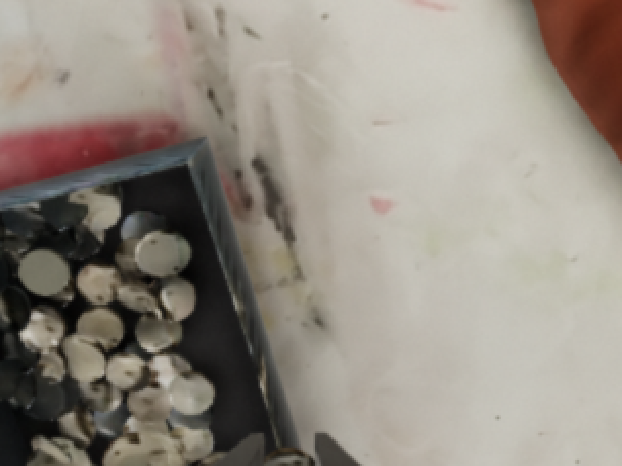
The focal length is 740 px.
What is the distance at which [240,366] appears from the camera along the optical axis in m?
0.218

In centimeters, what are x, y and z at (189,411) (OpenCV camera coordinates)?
(-3.6, 5.2, 21.8)

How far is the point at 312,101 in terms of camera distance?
0.649ft

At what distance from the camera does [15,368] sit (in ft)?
0.692

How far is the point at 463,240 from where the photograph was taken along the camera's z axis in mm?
209

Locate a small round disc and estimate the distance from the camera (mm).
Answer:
(287, 464), 169 mm

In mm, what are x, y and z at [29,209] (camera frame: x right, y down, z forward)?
(-76, -7, 200)

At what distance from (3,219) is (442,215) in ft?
0.395

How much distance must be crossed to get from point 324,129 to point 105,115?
0.195ft

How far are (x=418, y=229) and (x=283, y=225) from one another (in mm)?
38

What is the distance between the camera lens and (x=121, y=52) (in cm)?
19.4

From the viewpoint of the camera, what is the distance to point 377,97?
7.78 inches

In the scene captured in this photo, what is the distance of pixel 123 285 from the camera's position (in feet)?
0.672

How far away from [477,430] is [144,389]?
100 millimetres

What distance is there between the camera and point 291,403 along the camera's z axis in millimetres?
224
